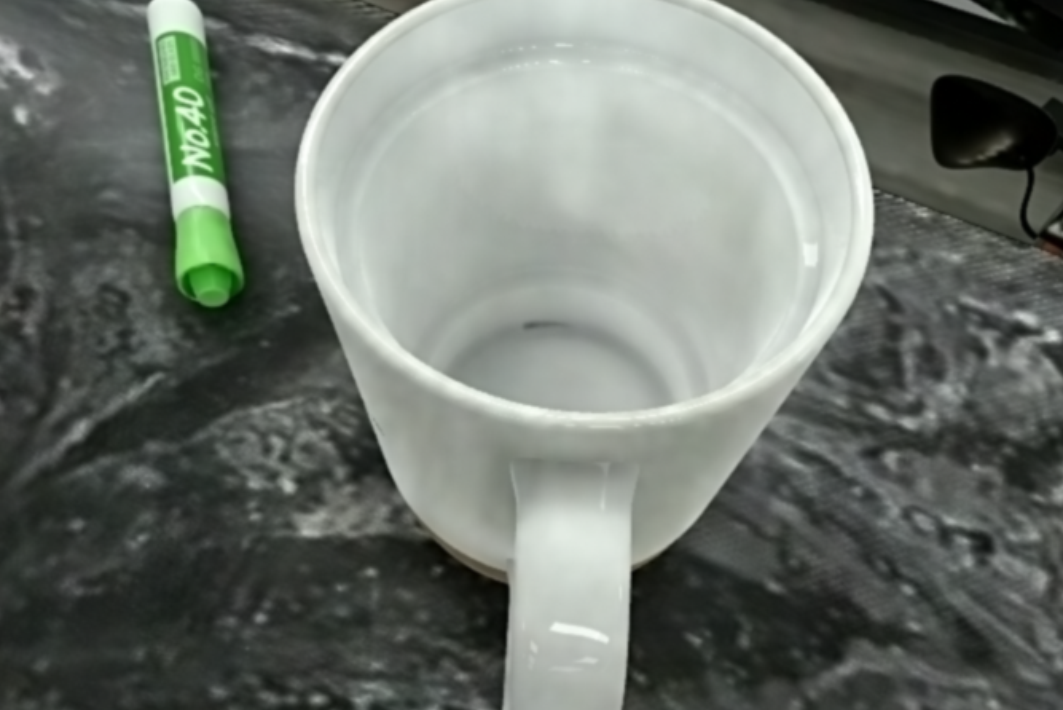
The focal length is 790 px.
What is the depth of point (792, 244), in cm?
13.4
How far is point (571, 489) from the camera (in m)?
0.11
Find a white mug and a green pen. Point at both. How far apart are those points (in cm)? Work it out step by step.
White mug: at (504, 152), depth ~ 16.3 cm
Green pen: at (206, 169), depth ~ 24.2 cm
Difference in the image plane ~ 9.7 cm
Depth difference = 24.2 - 16.3 = 7.9 cm
Total distance = sqrt(difference in the image plane**2 + depth difference**2) = sqrt(9.7**2 + 7.9**2) = 12.5 cm
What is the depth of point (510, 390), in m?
0.21
